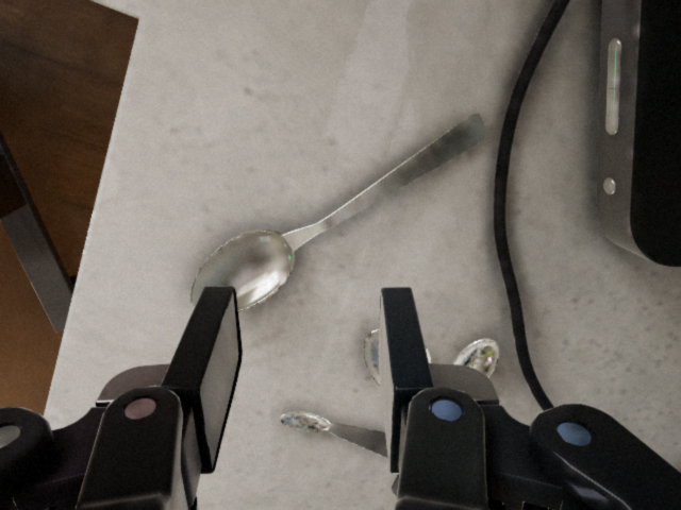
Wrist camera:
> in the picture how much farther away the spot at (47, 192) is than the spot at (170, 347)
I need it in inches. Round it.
roughly 33 inches
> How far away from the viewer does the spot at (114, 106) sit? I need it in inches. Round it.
roughly 42 inches
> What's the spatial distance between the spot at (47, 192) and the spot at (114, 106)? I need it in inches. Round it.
roughly 9 inches
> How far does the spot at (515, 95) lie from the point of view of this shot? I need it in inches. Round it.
roughly 10 inches
